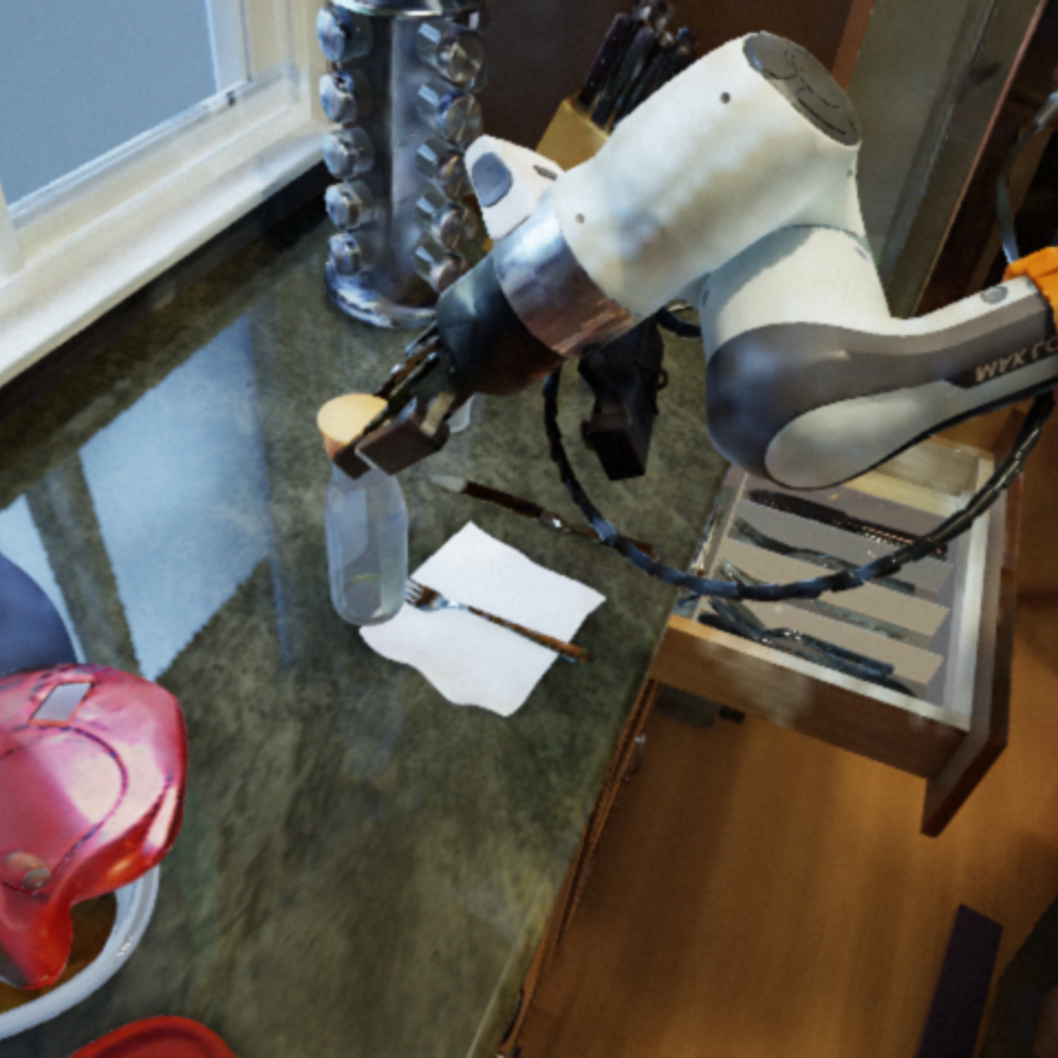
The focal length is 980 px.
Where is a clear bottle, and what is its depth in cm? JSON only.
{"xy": [358, 516], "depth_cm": 67.3}
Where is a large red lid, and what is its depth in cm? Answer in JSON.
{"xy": [104, 757], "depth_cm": 59.4}
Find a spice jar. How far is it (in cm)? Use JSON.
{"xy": [351, 95], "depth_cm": 94.4}
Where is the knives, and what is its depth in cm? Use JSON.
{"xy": [483, 494], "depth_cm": 91.7}
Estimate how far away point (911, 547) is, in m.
0.47
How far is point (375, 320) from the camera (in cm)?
109.5
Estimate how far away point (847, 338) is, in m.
0.45
